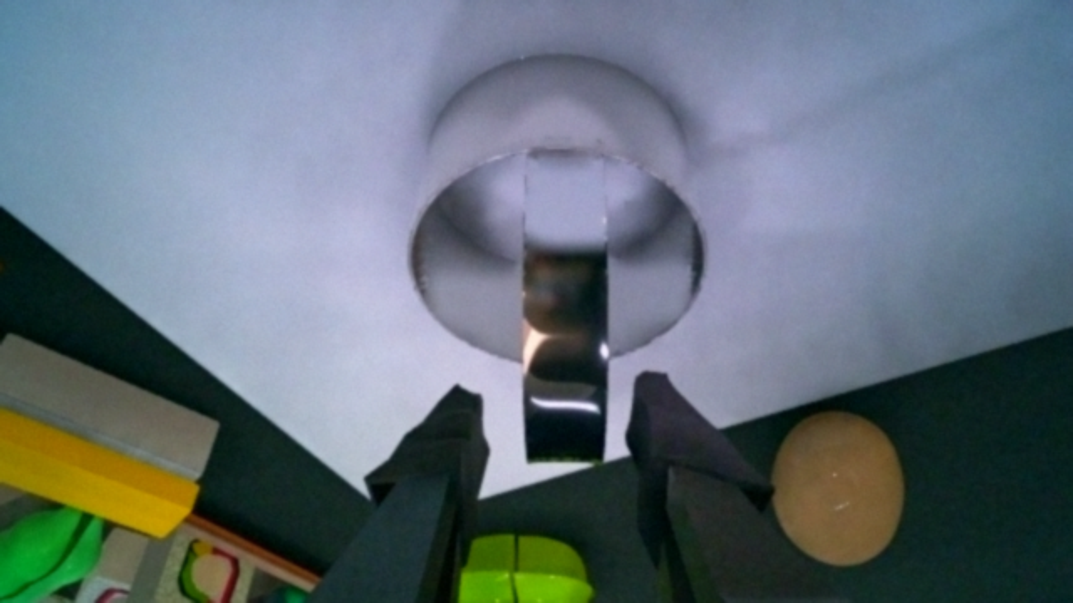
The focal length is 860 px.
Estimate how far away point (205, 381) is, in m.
0.28
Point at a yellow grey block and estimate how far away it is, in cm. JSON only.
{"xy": [82, 387], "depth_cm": 27.1}
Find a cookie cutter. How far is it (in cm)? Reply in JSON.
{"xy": [567, 354], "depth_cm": 14.5}
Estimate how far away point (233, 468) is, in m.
0.32
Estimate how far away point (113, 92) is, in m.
0.20
